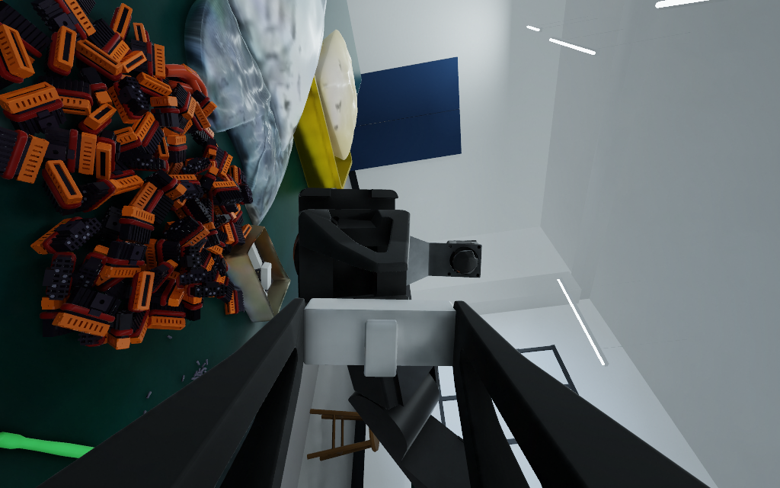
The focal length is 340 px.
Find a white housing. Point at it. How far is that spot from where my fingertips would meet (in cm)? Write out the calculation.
Where the fingertips would meet: at (379, 313), depth ≈ 11.1 cm
White housing: at (410, 325), depth ≈ 10.6 cm
Forward = object depth − fingertip depth = 10.6 − 11.1 = -0.5 cm
Right of the fingertips ≈ 1.0 cm
Down from the fingertips ≈ 0.3 cm
Straight-line distance = √(forward² + right² + down²) = √((-0.5)² + 1.0² + 0.3²) = 1.2 cm
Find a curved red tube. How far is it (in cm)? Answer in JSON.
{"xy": [190, 87], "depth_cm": 46.0}
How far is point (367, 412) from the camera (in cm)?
45.8
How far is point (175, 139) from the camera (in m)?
0.392
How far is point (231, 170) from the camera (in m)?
0.570
